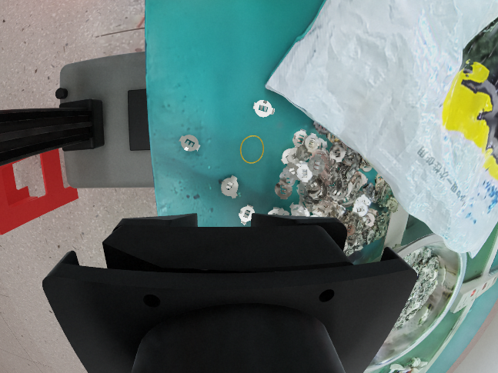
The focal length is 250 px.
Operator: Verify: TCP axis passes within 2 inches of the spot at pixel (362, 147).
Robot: no
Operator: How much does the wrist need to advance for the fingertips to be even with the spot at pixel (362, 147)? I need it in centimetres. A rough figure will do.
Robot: Something like 6 centimetres.
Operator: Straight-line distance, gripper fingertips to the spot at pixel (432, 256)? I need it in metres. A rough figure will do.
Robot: 0.36 metres in a straight line.
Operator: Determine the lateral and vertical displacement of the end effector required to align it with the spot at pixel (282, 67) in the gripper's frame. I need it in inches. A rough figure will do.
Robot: Move 2 inches right and 5 inches up.
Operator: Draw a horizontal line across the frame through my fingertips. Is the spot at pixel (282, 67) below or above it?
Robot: The spot at pixel (282, 67) appears above the fingertips in the frame.
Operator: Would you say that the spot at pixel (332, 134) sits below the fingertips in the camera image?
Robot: No.
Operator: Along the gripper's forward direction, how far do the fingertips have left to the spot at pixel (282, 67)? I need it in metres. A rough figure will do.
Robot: 0.10 metres from the fingertips.
